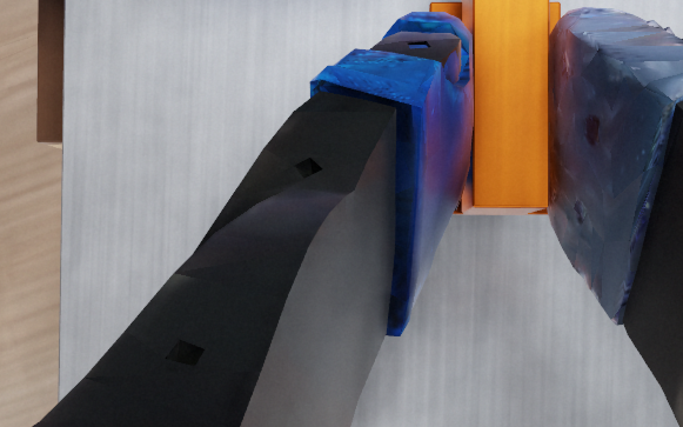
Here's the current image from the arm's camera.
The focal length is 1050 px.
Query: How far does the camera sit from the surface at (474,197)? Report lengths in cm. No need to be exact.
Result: About 11 cm from the camera.
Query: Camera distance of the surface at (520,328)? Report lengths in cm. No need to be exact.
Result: Maybe 15 cm.
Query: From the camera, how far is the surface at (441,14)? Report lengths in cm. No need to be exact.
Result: About 11 cm from the camera.
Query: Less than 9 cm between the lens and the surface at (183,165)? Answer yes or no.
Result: No
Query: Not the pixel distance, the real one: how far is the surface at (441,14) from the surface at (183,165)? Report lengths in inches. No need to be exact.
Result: Close to 2 in.
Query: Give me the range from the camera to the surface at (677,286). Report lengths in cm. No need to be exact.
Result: Depth: 9 cm.
